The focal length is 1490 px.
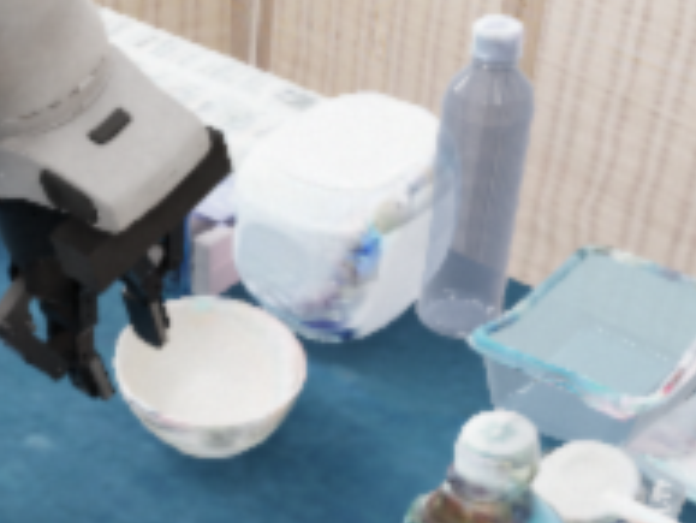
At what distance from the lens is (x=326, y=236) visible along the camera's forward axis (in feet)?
3.087

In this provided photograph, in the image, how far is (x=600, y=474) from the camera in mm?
866

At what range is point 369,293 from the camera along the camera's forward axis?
974mm

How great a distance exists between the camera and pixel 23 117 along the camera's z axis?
63.6 cm

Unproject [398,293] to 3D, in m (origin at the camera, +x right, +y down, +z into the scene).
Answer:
(0.032, 0.022, 1.005)

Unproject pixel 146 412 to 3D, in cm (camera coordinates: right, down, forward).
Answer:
(-11.7, 8.8, 86.0)

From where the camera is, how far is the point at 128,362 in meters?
0.909

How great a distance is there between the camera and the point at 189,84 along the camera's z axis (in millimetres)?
1152

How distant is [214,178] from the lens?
0.690 meters

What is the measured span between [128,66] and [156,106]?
2.6 centimetres

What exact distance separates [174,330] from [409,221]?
163mm

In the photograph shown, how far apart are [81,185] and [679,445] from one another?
1.469 ft

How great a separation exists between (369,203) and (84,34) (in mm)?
333

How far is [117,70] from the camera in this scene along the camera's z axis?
0.665 metres

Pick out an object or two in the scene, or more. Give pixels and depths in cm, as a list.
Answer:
- white long handled utensil (589, 488): 85.6 cm
- clear water bottle (477, 247): 98.1 cm
- round bowl (221, 402): 94.0 cm
- white container (373, 207): 94.6 cm
